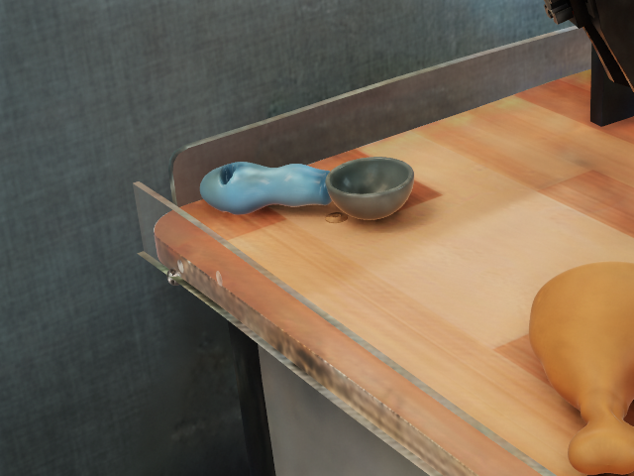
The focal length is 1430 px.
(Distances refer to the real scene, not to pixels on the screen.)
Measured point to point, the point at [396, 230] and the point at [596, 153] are 10.6cm apart.
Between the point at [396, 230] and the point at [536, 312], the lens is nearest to the point at [536, 312].
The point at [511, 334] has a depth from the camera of 48.4cm.
